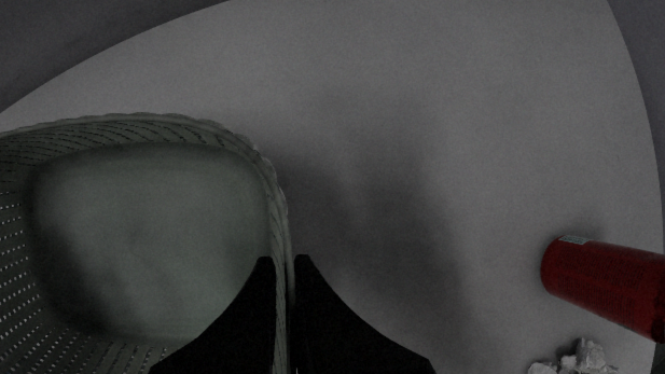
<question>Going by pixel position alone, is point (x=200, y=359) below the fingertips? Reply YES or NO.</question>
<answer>YES</answer>
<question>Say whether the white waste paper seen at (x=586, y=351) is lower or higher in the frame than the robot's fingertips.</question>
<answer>Lower</answer>
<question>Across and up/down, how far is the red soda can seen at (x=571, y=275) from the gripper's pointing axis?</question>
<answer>22.1 cm right / 5.1 cm down</answer>
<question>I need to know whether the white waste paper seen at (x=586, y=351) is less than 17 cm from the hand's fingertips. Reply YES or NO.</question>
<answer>NO</answer>
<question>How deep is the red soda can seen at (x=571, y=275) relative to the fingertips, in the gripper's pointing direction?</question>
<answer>Roughly 5.2 cm</answer>
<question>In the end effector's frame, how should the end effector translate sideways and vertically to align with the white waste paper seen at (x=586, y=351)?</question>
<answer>28.1 cm right / 13.1 cm down</answer>
